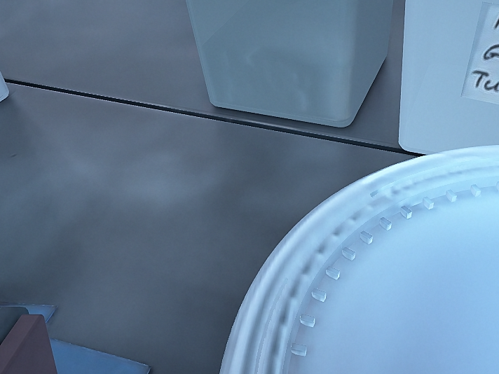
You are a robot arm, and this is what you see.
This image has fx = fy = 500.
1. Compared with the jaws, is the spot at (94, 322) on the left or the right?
Left.
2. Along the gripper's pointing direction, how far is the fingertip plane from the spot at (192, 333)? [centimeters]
28.2 cm.
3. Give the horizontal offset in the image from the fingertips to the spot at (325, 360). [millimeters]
14 mm to the right.
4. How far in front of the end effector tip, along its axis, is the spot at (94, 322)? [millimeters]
301 mm.
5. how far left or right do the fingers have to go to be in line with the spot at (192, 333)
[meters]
0.075 m to the left.
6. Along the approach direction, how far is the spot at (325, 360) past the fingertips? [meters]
0.061 m.
